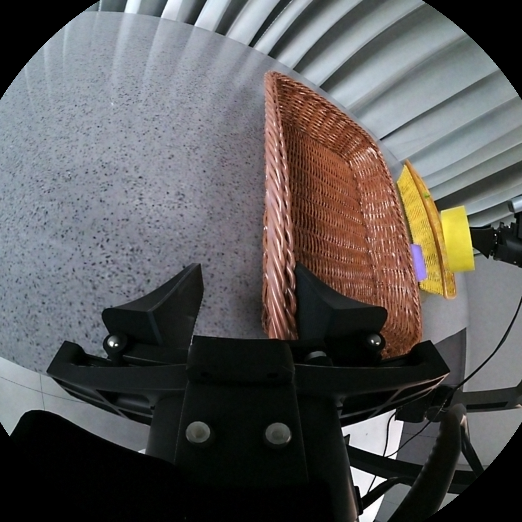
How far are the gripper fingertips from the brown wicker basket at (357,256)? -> 17.6 centimetres
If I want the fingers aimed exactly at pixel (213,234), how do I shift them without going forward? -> 2.7 centimetres to the left; 0.4 centimetres up
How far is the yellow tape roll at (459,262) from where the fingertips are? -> 33.0 centimetres
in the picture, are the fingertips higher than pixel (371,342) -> yes
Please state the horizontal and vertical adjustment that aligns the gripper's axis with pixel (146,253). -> 7.3 centimetres to the left; 0.6 centimetres up
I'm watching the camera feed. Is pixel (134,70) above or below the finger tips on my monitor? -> above
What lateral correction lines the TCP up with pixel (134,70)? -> 14.9 centimetres to the left
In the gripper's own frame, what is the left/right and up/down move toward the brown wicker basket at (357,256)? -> 13.5 centimetres to the right; 4.8 centimetres down
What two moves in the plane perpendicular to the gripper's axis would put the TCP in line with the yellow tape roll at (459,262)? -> 31.9 centimetres to the right; 4.3 centimetres down
